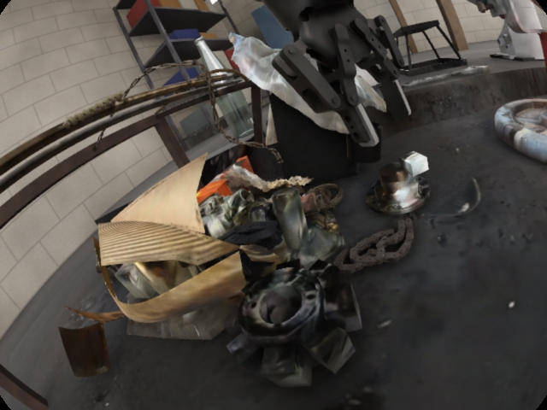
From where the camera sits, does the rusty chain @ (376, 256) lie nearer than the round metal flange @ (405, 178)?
yep
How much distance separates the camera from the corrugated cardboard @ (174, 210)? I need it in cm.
11.4 centimeters
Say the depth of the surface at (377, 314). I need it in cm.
12.3 centimeters
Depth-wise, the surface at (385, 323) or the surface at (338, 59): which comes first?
the surface at (385, 323)
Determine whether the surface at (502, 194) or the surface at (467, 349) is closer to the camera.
the surface at (467, 349)
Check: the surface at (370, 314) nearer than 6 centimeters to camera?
nope
